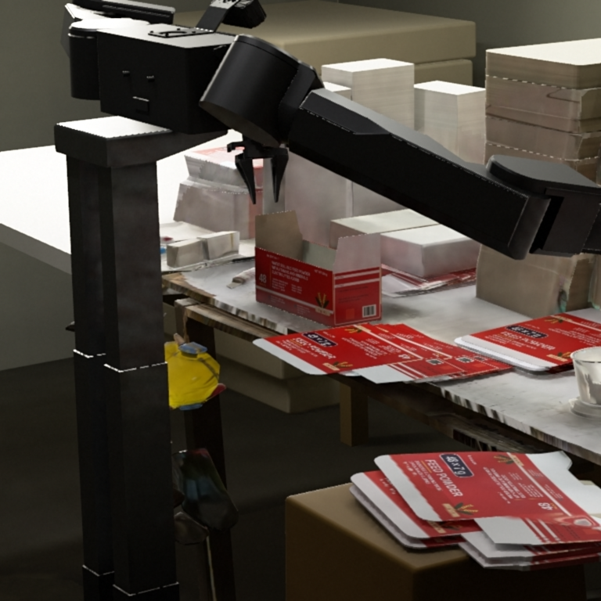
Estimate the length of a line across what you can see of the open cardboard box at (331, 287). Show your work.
Physical size ≈ 14.5 cm
Endpoints: (322, 324), (344, 237)
Size in the image = √((344 - 322)² + (324 - 237)²) = 90 px
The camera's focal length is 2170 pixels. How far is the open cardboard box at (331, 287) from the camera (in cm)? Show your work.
Depth = focal length · physical size / size in the image = 2170 · 14.5 / 90 = 349.6 cm
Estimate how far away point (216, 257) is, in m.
3.833
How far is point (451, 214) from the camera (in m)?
2.713
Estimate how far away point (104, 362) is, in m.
3.051
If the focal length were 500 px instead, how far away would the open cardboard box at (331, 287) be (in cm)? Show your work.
Depth = focal length · physical size / size in the image = 500 · 14.5 / 90 = 80.6 cm
